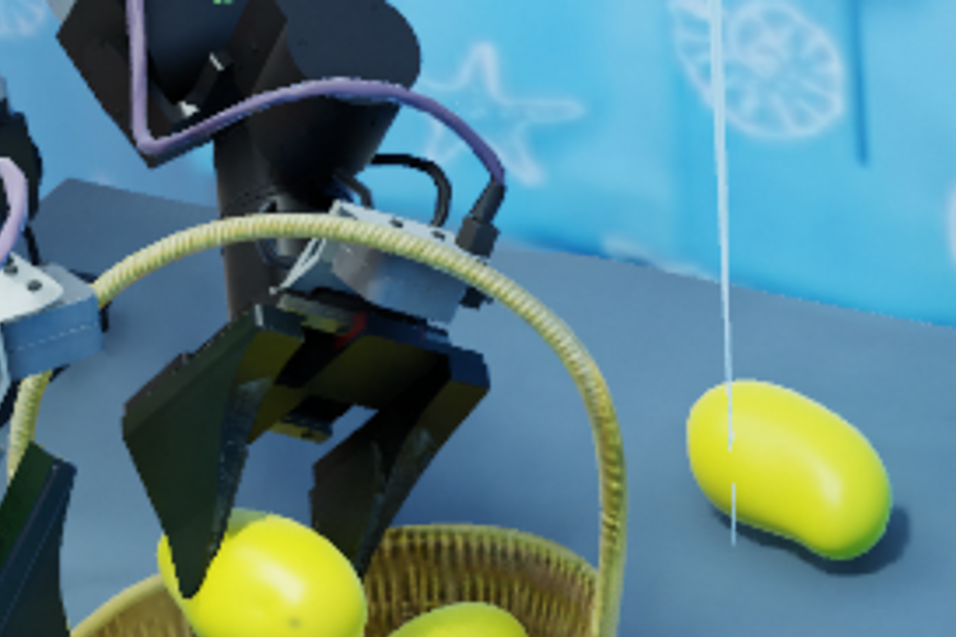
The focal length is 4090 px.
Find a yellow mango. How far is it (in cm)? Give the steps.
Location: (828, 502)
Endpoints: (763, 530), (815, 403)
Apparent size = sqrt((815 - 763)^2 + (530 - 403)^2) = 137 px
Actual size ≈ 6.2 cm
Depth = focal length * actual size / apparent size = 4090 * 6.2 / 137 = 185.1 cm
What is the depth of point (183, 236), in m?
1.579
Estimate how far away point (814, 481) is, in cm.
182.5
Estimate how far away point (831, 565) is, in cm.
184.7
